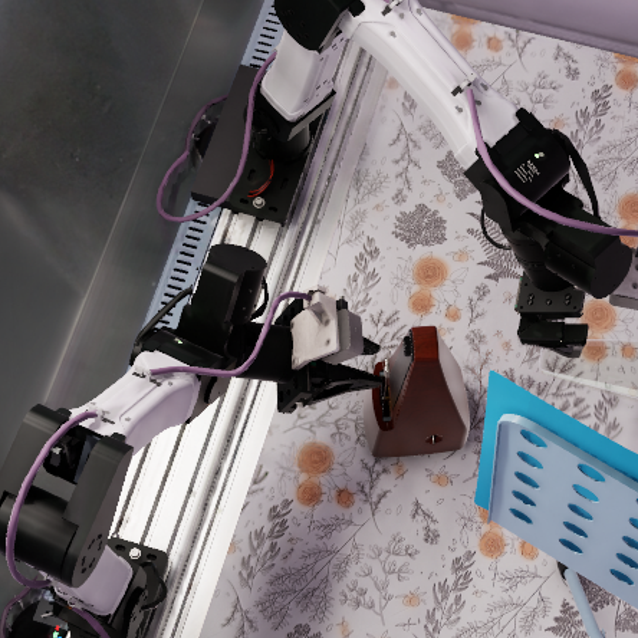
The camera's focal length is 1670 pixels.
Operator: Distance between the clear tapered container at x=635, y=371 and point x=82, y=105 please
(in m)
Robot: Approximately 0.72 metres
Operator: Quick one: depth of point x=325, y=301 in m?
Robot: Approximately 1.59 metres
Operator: camera to the clear tapered container at x=635, y=371 distance pls
(in m)
Robot: Approximately 1.85 metres
Operator: Estimate how far from the lens point x=220, y=117 is. (in m)
Robot: Approximately 1.97 metres
Operator: What's the depth to point x=82, y=105 in m?
Robot: Approximately 2.01 metres
Operator: Is point x=95, y=199 more distant from the camera than 4.3 metres?
Robot: No
